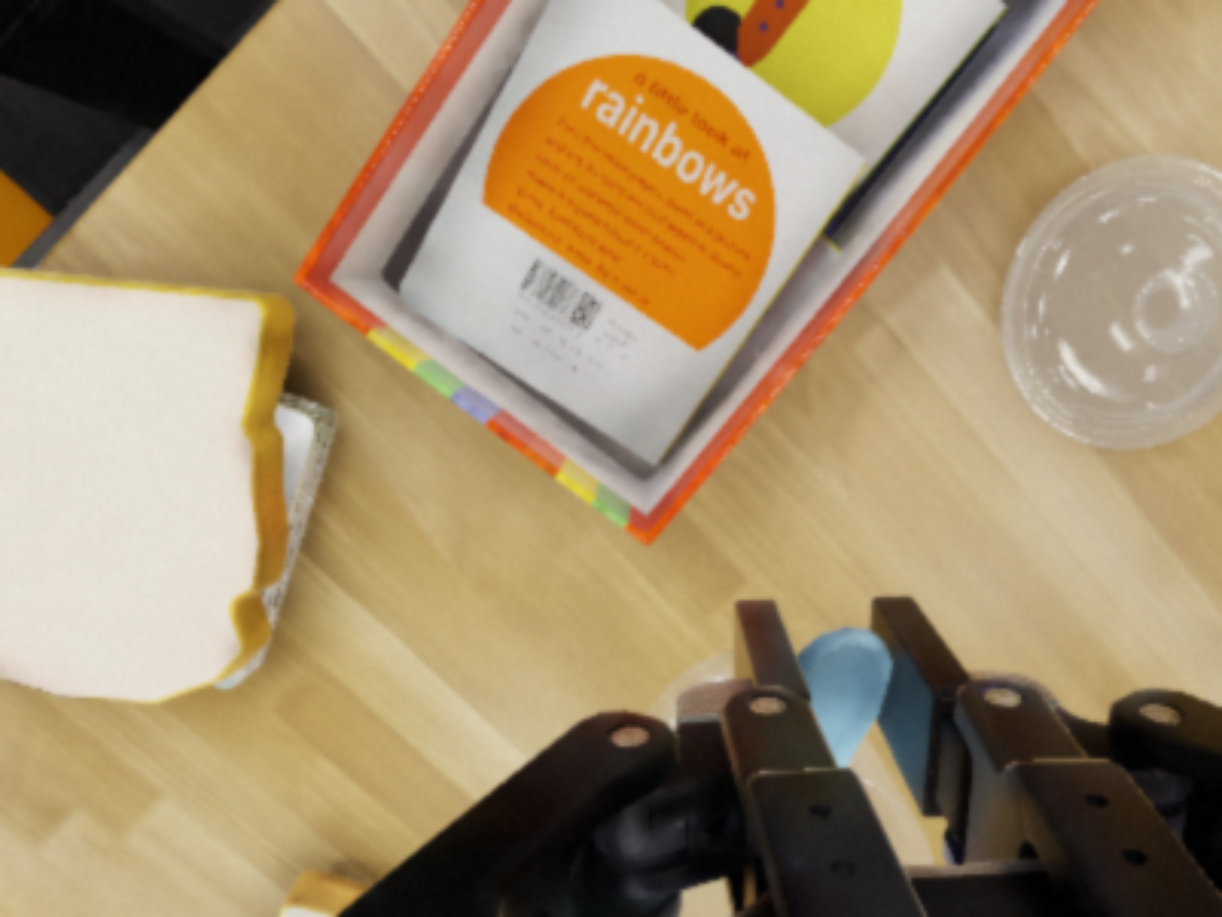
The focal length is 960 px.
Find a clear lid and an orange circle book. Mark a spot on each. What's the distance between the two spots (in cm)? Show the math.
Clear lid: at (1092, 309), depth: about 30.7 cm
Orange circle book: at (687, 211), depth: about 25.5 cm
Offset across the image: about 13.0 cm
Depth offset = 30.7 - 25.5 = 5.2 cm
Total distance = sqrt(offset across the image^2 + depth offset^2) = sqrt(13.0^2 + 5.2^2) = 14.0 cm
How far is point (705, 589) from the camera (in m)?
0.347
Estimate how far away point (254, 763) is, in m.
0.358
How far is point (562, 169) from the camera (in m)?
0.252
